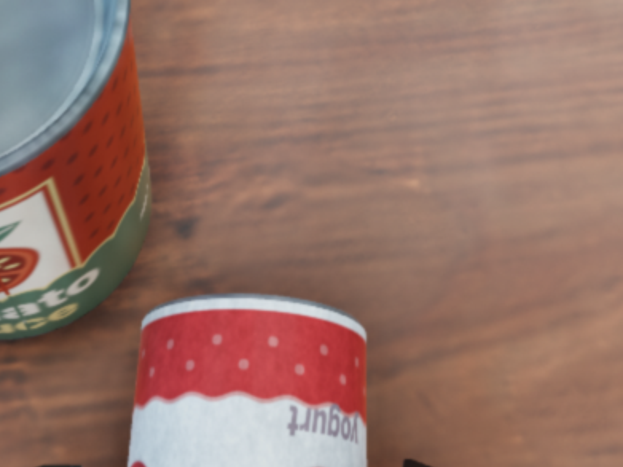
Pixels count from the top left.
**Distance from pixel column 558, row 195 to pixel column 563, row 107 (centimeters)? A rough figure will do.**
2

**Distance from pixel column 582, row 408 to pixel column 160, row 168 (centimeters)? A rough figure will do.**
11

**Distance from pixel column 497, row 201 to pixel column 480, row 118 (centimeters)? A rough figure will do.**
2

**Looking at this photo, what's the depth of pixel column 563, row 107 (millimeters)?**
248

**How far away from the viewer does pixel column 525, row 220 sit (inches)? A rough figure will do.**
9

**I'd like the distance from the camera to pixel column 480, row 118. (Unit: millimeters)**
244

